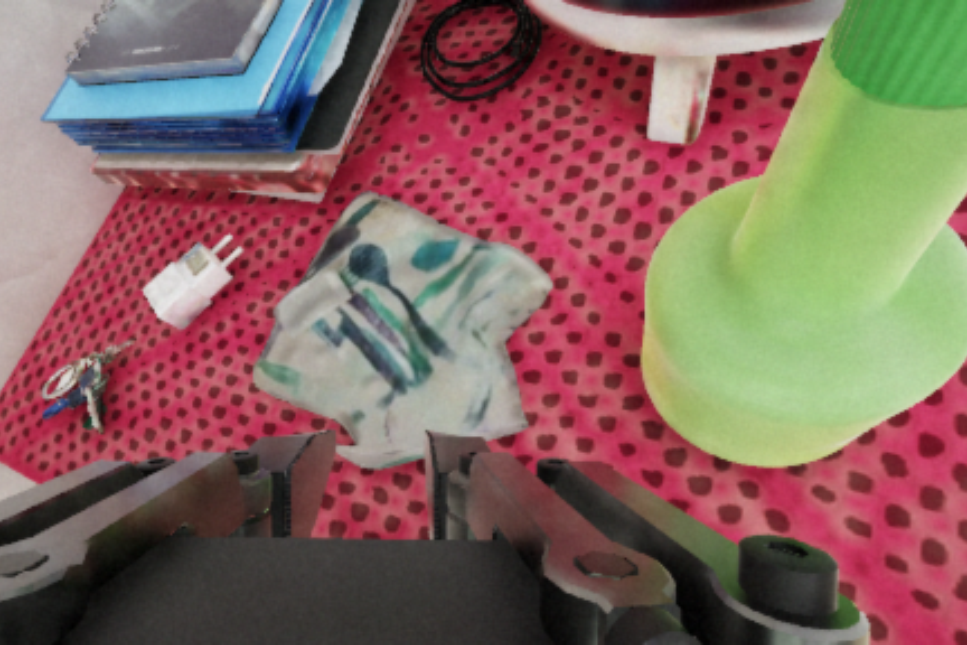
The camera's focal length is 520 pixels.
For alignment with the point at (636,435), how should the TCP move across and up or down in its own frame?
10.9 cm right, 1.7 cm down
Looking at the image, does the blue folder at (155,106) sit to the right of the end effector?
No
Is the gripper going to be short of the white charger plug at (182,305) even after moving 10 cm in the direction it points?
Yes
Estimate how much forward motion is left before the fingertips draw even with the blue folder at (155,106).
18.7 cm
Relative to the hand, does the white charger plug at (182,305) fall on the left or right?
Left
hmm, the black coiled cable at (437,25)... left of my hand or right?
Right
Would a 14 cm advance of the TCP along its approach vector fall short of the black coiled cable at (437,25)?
Yes
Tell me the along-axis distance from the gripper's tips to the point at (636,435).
7.1 cm
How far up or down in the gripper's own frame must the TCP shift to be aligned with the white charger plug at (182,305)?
4.0 cm up
